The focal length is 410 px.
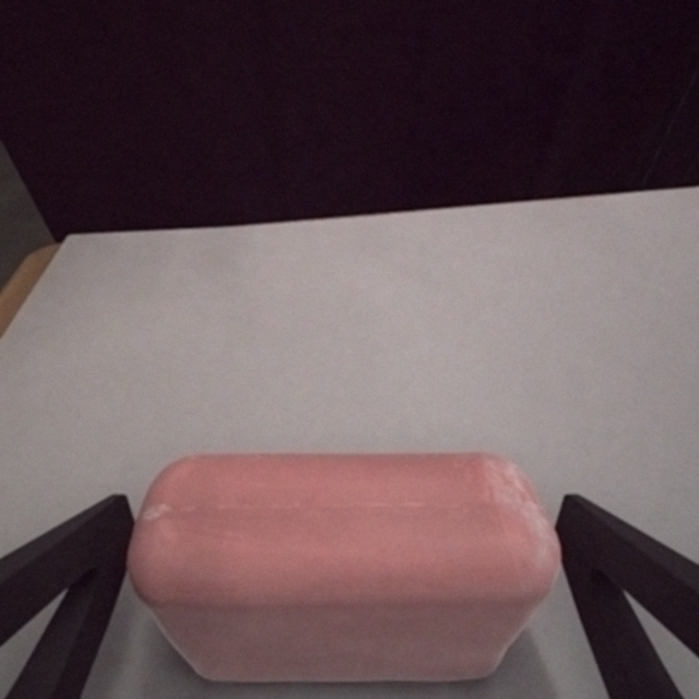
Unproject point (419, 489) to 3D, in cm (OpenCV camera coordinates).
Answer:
(1.3, 2.6, 7.5)

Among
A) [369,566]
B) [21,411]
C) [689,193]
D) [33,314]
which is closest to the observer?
[369,566]

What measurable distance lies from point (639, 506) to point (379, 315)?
0.423 feet

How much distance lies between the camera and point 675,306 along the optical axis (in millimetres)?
214

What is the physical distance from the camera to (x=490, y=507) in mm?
73

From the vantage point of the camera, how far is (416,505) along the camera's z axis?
73 millimetres

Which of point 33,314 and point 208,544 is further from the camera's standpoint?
point 33,314

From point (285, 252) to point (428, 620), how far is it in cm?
22.0

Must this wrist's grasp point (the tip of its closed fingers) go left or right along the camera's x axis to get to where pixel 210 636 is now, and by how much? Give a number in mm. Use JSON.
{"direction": "left", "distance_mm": 25}

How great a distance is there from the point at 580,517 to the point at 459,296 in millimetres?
149

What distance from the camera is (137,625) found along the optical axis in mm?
109

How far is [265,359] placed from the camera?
0.184 m

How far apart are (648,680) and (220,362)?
0.166 meters

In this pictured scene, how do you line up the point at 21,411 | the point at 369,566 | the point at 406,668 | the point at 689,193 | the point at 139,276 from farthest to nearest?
the point at 689,193 > the point at 139,276 > the point at 21,411 > the point at 406,668 > the point at 369,566

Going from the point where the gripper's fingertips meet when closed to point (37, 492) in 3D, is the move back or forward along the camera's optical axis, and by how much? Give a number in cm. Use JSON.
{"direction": "forward", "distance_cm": 4.2}

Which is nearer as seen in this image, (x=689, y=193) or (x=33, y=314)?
(x=33, y=314)

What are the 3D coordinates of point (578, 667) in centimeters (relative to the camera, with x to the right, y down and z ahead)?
(5.7, 8.0, 10.2)

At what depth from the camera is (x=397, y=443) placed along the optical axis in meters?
0.151

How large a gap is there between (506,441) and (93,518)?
13.0 cm

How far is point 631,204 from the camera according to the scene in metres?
0.308

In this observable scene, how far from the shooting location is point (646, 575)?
68 millimetres

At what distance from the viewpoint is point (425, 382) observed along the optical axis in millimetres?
174

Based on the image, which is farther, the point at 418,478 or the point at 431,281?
the point at 431,281

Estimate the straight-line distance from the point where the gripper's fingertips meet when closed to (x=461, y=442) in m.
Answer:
0.071

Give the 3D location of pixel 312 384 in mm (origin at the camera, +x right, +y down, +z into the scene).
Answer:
(-15, 15, 173)

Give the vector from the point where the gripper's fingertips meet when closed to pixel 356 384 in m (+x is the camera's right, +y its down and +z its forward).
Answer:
(0.004, -0.023, 0.078)

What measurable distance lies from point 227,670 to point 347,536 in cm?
5.0
